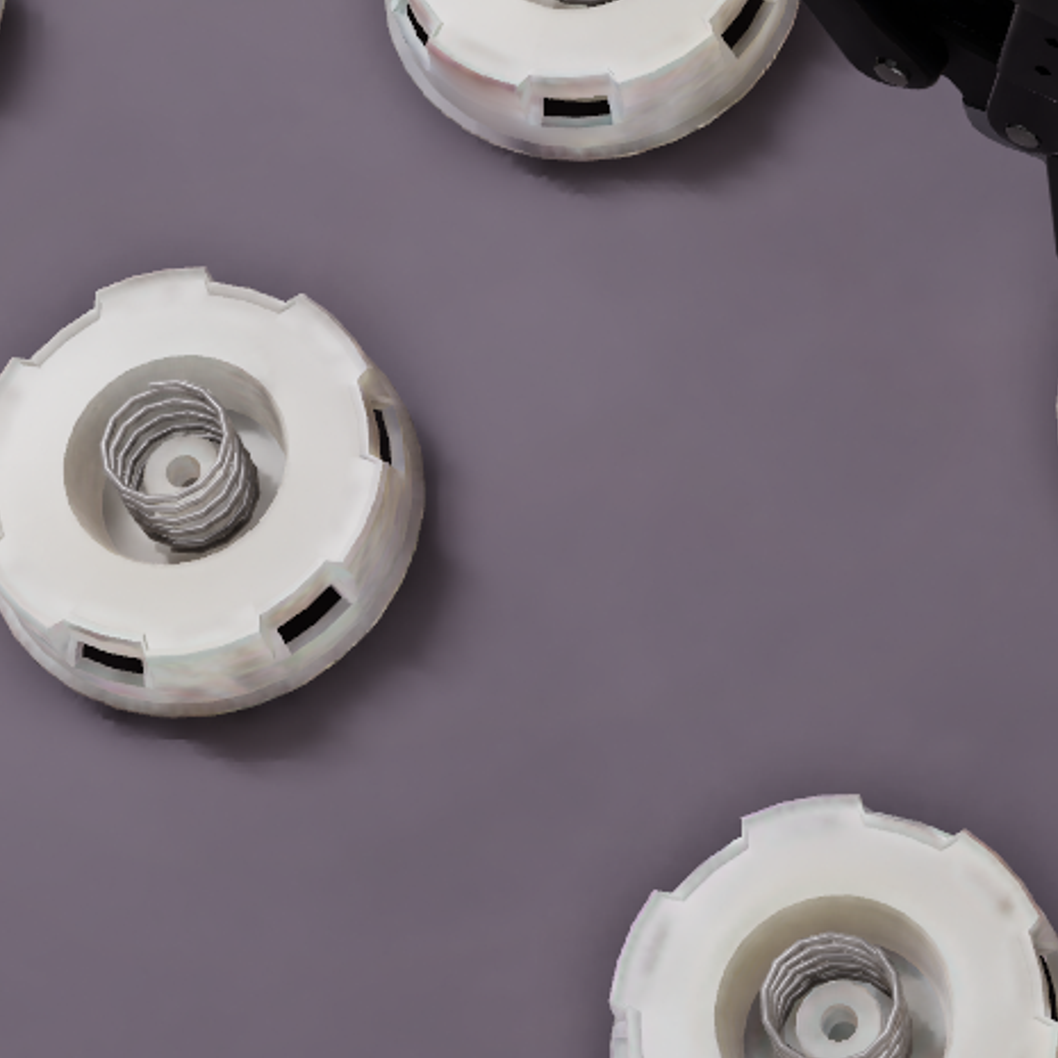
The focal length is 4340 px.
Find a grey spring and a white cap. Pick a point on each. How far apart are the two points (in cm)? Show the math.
Grey spring: at (870, 968), depth ≈ 58.8 cm
White cap: at (58, 590), depth ≈ 61.7 cm
Offset across the image ≈ 12.6 cm
Depth offset = 61.7 − 58.8 = 2.9 cm
Straight-line distance = √(offset across the image² + depth offset²) = √(12.6² + 2.9²) = 12.9 cm
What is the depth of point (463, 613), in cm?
63.1
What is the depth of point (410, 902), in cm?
61.2
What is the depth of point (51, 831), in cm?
62.0
